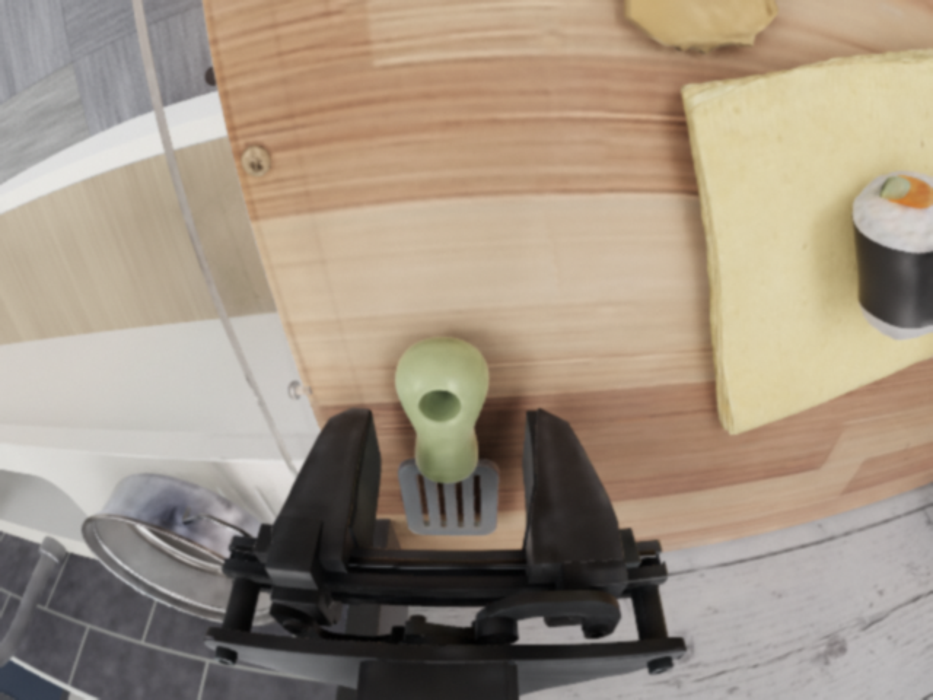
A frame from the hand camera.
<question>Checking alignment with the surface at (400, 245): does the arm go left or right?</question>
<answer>Confirmed: left.</answer>
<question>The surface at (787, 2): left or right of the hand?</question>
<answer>That's right.</answer>
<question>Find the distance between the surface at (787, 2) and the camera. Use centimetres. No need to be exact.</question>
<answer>It's 7 centimetres away.</answer>
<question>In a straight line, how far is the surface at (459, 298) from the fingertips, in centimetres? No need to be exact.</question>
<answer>Roughly 4 centimetres.</answer>
